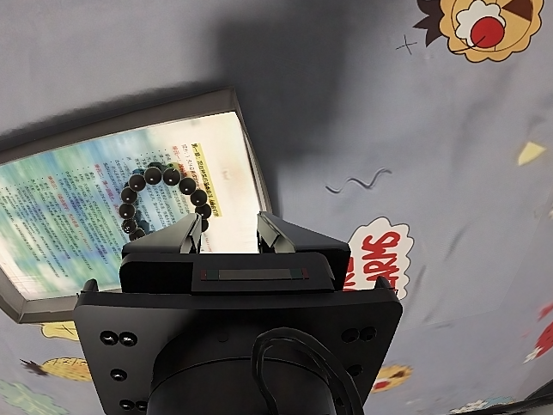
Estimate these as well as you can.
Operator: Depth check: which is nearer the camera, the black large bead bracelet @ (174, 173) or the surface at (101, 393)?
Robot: the surface at (101, 393)
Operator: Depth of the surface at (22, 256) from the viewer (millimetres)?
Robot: 337 mm
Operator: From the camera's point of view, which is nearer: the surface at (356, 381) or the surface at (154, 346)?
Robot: the surface at (154, 346)
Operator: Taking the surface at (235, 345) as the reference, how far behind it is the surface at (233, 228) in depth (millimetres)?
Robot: 245 mm
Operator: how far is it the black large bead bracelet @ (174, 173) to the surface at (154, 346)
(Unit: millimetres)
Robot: 195 mm
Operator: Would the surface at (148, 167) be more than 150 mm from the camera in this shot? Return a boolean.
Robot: true
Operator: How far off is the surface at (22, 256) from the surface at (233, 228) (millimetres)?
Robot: 218 mm
